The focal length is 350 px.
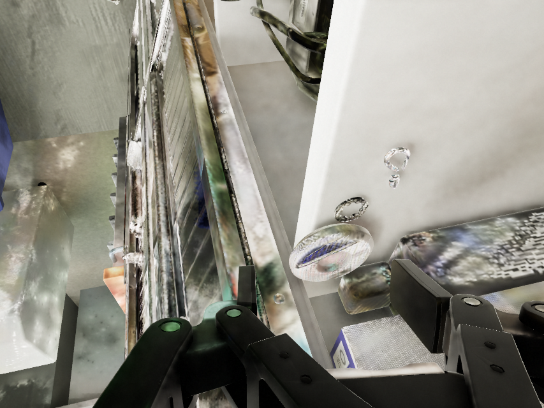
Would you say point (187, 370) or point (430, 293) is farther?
point (430, 293)

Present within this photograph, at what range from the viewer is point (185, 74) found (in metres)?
0.345

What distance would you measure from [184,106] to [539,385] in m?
0.384

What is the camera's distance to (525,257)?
0.190m

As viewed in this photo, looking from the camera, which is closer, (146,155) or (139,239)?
(146,155)

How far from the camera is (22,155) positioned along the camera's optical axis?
62.61 inches

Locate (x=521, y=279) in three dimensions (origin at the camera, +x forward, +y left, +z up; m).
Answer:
(0.183, -0.124, -0.038)

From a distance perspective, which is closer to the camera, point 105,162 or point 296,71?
point 296,71

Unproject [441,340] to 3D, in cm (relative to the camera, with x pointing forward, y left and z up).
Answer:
(12.5, -5.9, -4.7)

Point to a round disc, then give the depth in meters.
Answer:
(335,259), 0.187 meters

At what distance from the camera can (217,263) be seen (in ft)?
0.695

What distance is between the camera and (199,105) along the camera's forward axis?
308 millimetres

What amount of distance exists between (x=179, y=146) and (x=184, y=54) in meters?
0.100

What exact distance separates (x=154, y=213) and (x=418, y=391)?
397mm

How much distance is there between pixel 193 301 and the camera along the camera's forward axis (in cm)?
29.6

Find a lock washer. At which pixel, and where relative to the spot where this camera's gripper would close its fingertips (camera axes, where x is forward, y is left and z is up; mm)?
(338, 214), offset (4, -9, 29)

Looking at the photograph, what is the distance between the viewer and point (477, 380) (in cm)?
7.6

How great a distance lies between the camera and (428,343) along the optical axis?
0.129 meters
